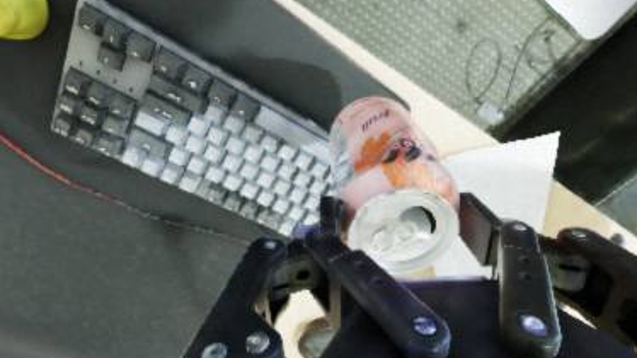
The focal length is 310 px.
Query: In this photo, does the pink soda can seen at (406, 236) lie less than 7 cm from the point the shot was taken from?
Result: No
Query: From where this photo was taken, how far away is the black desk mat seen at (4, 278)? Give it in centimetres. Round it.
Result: ~45 cm
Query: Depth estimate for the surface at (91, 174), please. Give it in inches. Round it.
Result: ~14 in
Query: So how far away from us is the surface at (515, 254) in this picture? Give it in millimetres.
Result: ~95 mm
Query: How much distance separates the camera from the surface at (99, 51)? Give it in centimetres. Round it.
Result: ~27 cm
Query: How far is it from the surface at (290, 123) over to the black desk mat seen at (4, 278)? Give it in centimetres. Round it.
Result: ~49 cm
